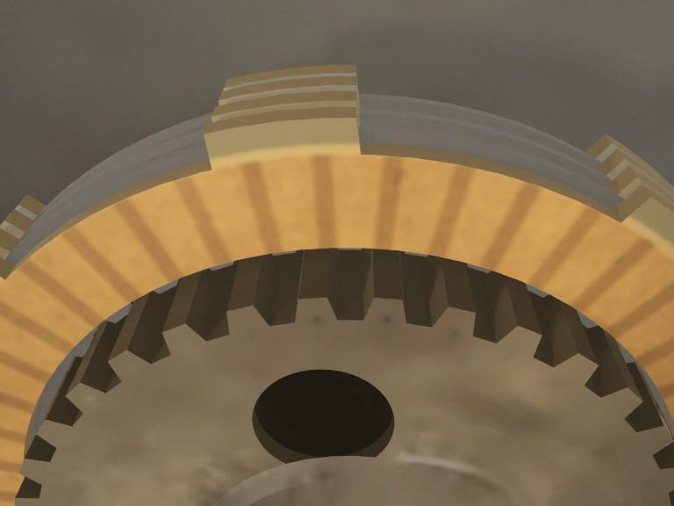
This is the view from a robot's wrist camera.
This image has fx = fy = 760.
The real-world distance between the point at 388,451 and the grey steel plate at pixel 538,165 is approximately 3.8 centimetres.
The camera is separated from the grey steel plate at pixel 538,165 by 8.1 centimetres.
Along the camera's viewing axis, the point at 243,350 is 8.3 centimetres out.
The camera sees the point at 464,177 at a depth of 7.9 centimetres.
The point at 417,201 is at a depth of 8.0 centimetres.
